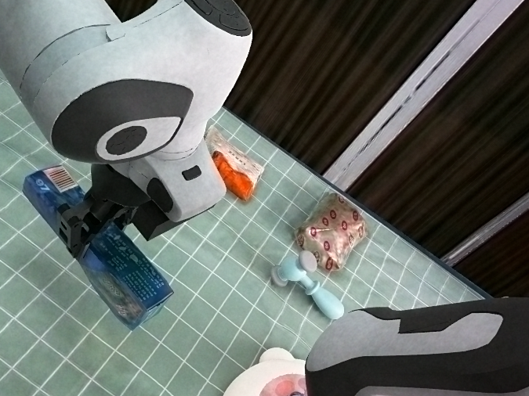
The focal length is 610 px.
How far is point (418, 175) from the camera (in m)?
1.284
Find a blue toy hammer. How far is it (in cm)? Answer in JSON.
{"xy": [335, 306], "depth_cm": 92.0}
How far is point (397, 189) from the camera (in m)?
1.311
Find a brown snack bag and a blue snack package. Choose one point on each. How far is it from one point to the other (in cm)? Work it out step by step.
Brown snack bag: pixel (334, 238), depth ≈ 99.2 cm
Blue snack package: pixel (141, 279), depth ≈ 65.9 cm
Offset across the image ≈ 26.0 cm
Depth offset = 99.2 − 65.9 = 33.3 cm
Distance = √(offset across the image² + depth offset²) = √(26.0² + 33.3²) = 42.2 cm
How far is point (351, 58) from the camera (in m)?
1.134
